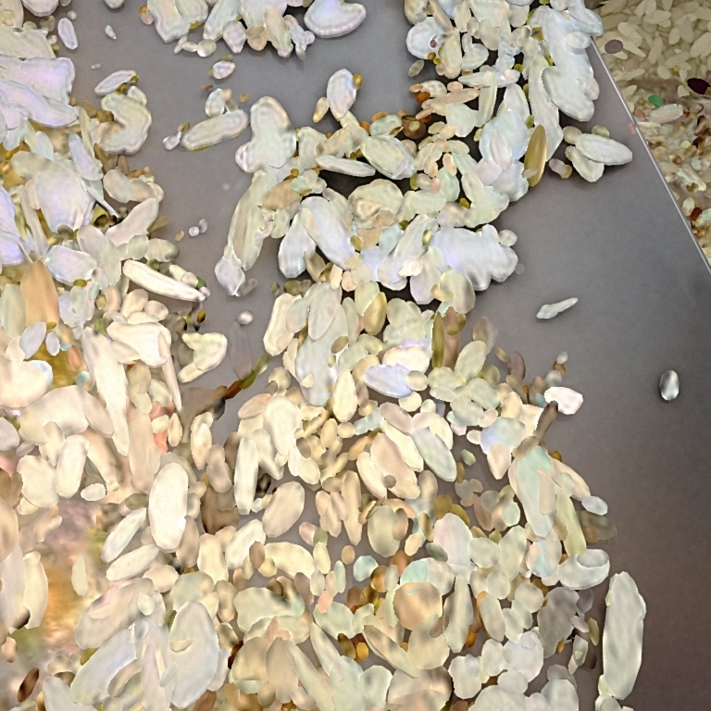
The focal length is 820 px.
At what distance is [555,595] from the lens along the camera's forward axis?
450mm

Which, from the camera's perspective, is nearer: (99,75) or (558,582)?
(558,582)

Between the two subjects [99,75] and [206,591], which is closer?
[206,591]

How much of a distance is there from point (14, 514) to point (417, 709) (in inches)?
9.25

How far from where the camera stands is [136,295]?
1.636ft

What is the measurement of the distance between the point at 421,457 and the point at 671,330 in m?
0.163

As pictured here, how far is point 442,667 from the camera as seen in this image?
1.450ft

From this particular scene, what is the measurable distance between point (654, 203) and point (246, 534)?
12.22 inches

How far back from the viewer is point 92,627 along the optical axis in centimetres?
45.1

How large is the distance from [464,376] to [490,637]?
0.145 meters

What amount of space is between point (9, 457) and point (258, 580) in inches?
6.01

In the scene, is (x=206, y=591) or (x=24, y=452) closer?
(x=24, y=452)

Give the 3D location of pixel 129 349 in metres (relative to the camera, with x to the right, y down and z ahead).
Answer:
(-0.132, -0.004, 0.477)

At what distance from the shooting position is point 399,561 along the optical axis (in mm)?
453

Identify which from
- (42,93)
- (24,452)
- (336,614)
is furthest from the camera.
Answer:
(42,93)

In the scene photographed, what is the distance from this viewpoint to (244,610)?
45.4cm

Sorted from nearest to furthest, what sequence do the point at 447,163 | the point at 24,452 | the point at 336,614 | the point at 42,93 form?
1. the point at 24,452
2. the point at 336,614
3. the point at 447,163
4. the point at 42,93

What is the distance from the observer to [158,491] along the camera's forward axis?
0.467m

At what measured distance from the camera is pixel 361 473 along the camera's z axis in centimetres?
45.3

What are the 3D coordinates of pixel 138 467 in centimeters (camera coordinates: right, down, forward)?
(-12.5, 6.5, 46.9)

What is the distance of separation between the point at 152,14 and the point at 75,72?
0.063 meters

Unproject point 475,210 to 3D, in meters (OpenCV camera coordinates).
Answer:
(0.072, -0.086, 0.487)

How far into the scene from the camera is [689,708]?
437 millimetres
